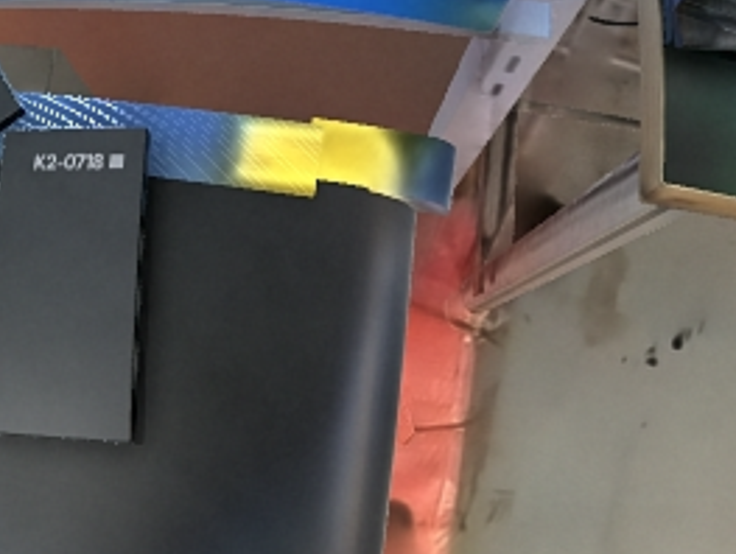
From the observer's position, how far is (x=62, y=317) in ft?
0.66

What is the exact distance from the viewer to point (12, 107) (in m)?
0.21

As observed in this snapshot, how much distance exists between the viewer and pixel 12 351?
197 millimetres

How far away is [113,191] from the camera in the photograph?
0.21m

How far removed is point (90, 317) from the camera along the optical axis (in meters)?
0.20
